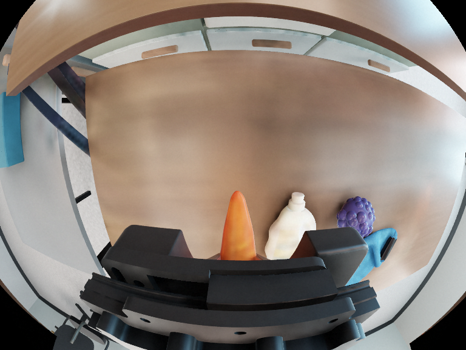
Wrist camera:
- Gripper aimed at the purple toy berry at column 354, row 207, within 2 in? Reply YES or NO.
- NO
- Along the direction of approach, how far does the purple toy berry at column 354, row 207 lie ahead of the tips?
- Roughly 0.038 m.
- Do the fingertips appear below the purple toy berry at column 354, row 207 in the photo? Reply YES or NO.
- YES.
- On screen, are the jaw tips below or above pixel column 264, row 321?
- Above.
